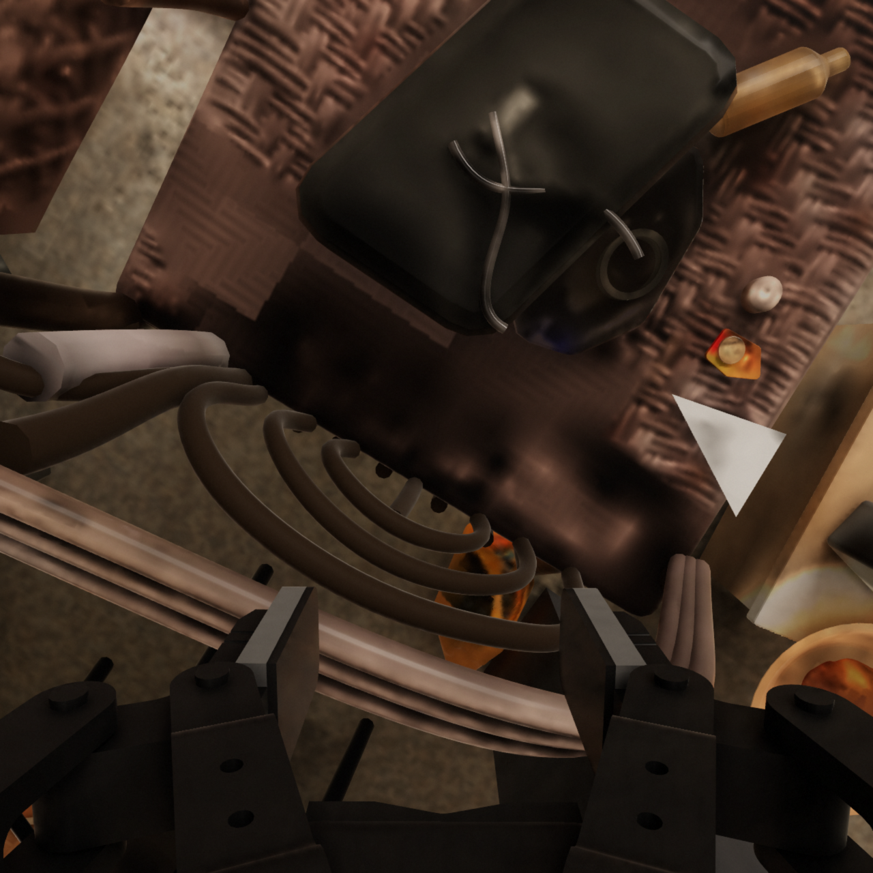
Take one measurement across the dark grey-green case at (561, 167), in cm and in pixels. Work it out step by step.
Real size ≈ 21.4 cm
Endpoints: (413, 68), (686, 252)
Apparent size = √((686 − 413)² + (252 − 68)²) = 329 px
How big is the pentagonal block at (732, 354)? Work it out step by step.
Real size ≈ 4.1 cm
Endpoints: (712, 343), (760, 371)
Apparent size = √((760 − 712)² + (371 − 343)²) = 56 px
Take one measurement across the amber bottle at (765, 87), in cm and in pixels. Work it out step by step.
Real size ≈ 3.4 cm
Endpoints: (756, 64), (777, 114)
Apparent size = √((777 − 756)² + (114 − 64)²) = 54 px
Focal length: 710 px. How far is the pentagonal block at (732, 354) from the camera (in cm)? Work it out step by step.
Distance from the camera = focal length × real size / apparent size = 710 × 4.1 / 56 = 52.0 cm
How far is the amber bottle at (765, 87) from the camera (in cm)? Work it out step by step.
Distance from the camera = focal length × real size / apparent size = 710 × 3.4 / 54 = 44.7 cm
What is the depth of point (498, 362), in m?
0.52
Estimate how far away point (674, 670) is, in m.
0.11
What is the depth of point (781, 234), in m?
0.50
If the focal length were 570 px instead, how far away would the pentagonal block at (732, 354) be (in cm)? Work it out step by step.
Distance from the camera = focal length × real size / apparent size = 570 × 4.1 / 56 = 41.7 cm
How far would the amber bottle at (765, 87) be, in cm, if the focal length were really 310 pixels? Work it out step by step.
Distance from the camera = focal length × real size / apparent size = 310 × 3.4 / 54 = 19.5 cm
